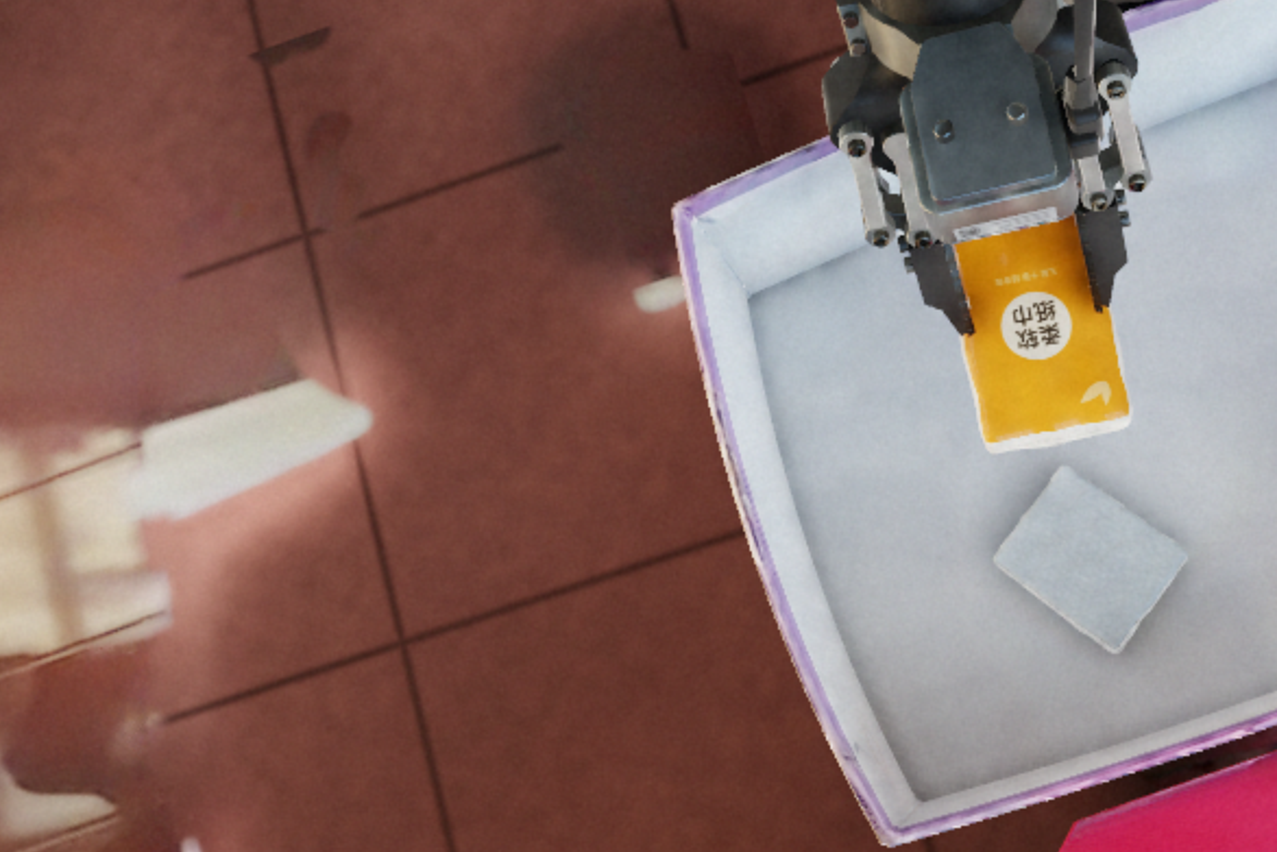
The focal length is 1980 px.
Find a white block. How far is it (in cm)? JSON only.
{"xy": [1105, 602], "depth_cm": 74.5}
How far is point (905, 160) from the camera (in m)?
0.588
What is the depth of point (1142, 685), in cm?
76.4
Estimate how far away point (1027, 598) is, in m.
0.780
